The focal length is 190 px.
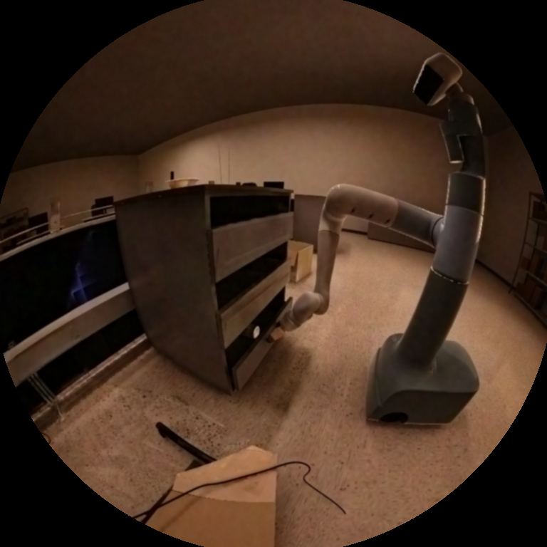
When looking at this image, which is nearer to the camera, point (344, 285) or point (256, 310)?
point (256, 310)

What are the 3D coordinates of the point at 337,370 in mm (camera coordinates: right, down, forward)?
(343, 523, 919)

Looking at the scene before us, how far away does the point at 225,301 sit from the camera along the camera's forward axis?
776 millimetres

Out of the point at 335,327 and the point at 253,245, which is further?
the point at 335,327

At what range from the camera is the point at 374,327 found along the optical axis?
1.252 m

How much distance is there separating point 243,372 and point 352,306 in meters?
1.155

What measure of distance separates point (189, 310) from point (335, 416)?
75.1cm

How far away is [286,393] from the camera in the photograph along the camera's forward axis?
79.7cm

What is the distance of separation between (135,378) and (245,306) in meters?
0.787

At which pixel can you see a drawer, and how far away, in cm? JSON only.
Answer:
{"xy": [236, 242], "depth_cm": 53.6}

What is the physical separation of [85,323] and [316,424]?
113.3cm

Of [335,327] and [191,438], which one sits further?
[335,327]

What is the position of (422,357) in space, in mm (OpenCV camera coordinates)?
(535, 301, 511)

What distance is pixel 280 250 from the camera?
1018 millimetres

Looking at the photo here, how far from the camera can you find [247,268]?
110.9cm

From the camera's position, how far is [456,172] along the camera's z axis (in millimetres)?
333

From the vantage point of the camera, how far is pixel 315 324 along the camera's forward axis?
1306 millimetres

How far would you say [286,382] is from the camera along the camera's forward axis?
33.74 inches
